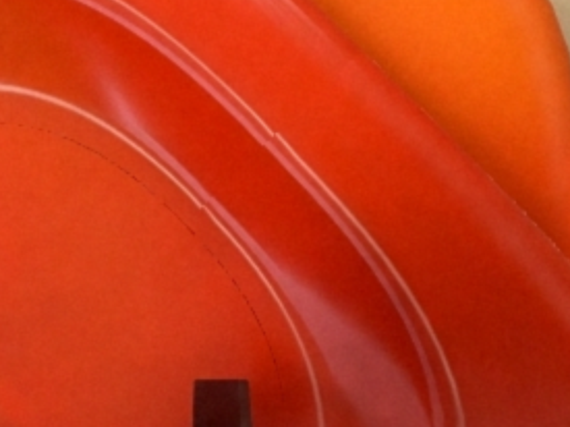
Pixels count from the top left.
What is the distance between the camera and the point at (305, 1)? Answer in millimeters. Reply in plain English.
The distance between the lens and the point at (305, 1) is 153 mm.

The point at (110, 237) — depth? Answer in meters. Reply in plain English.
Looking through the camera, the point at (110, 237) is about 0.178 m away.

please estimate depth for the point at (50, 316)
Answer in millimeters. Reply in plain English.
The point at (50, 316) has a depth from the camera of 183 mm.

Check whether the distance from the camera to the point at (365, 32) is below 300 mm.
yes

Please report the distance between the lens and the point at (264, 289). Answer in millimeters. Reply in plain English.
From the viewpoint of this photo, the point at (264, 289) is 176 mm away.

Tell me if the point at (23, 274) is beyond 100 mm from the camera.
yes

